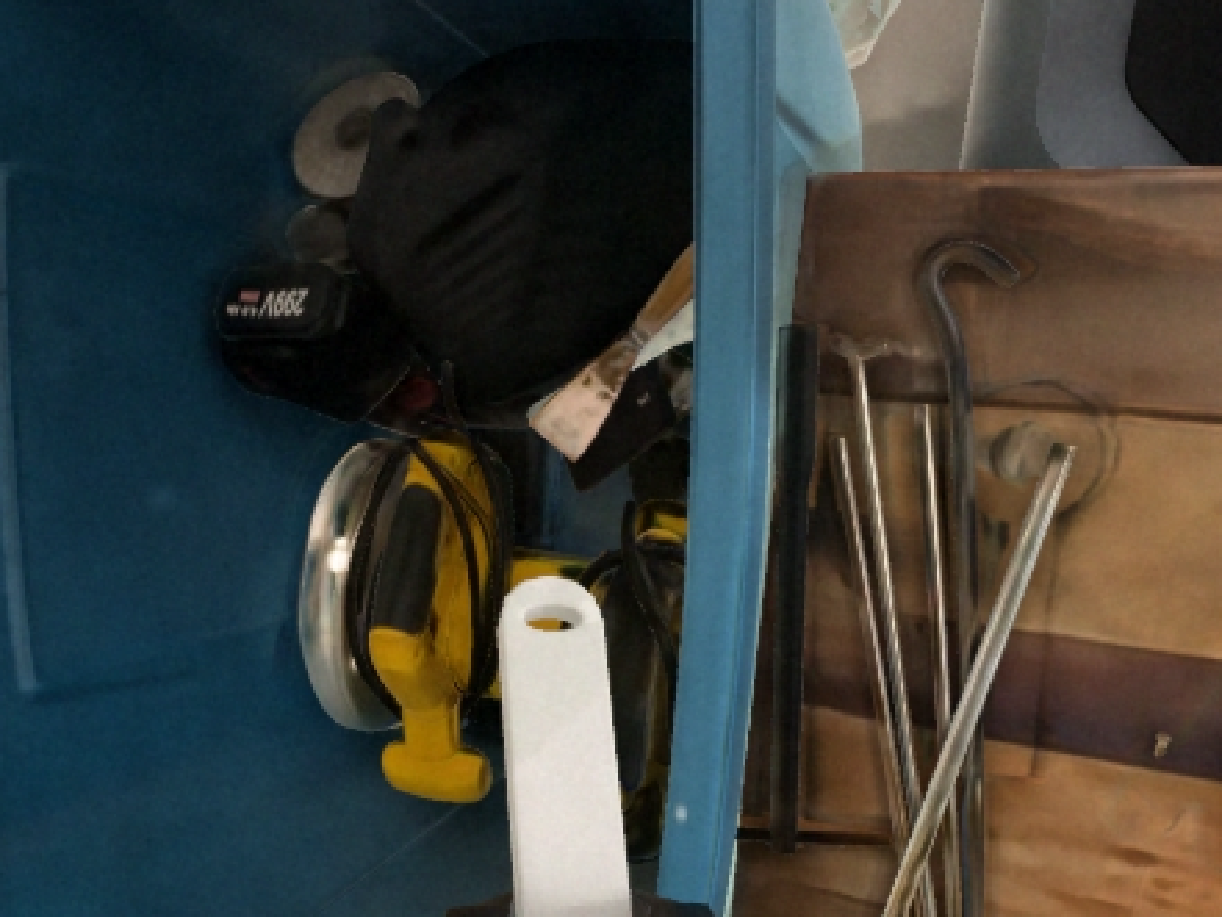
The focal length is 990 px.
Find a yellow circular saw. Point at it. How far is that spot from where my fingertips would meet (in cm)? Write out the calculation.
Where the fingertips would meet: pixel (573, 903), depth ≈ 22.6 cm
Yellow circular saw: pixel (381, 613), depth ≈ 61.3 cm
Ahead = object depth − fingertip depth = 61.3 − 22.6 = 38.7 cm
Right of the fingertips ≈ -10.7 cm
Down from the fingertips ≈ -5.3 cm
Straight-line distance = √(ahead² + right² + down²) = √(38.7² + (-10.7)² + (-5.3)²) = 40.5 cm
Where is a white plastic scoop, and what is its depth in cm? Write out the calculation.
Location: (566, 907)
Opposite edges: (507, 801), (620, 797)
Size in the image = √((620 − 507)² + (801 − 797)²) = 113 px
Physical size ≈ 2.5 cm
Depth = focal length × physical size / size in the image = 990 × 2.5 / 113 = 21.9 cm
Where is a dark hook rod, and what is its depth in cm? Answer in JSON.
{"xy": [976, 256], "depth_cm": 39.3}
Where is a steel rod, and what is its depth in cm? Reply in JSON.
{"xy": [918, 840], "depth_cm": 42.3}
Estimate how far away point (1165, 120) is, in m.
0.745
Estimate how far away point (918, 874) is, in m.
0.426
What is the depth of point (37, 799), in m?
0.661
